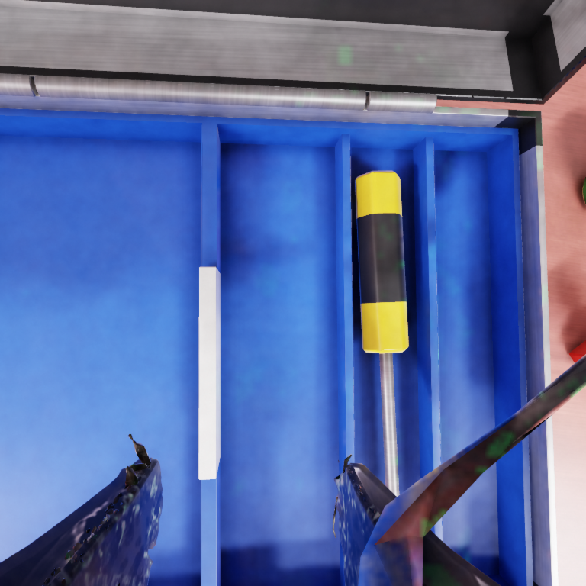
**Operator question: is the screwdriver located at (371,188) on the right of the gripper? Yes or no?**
Yes.

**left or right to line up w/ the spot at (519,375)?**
Right!

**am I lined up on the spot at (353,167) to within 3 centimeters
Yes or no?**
No.

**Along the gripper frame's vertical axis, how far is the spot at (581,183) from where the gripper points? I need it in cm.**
You'd move 4 centimeters up.

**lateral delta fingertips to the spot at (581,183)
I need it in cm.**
About 22 centimeters right, I think.

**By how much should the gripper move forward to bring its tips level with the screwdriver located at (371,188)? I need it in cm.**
8 centimeters from the fingertips.

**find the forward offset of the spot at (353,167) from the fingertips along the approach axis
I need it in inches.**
Still 4 inches.

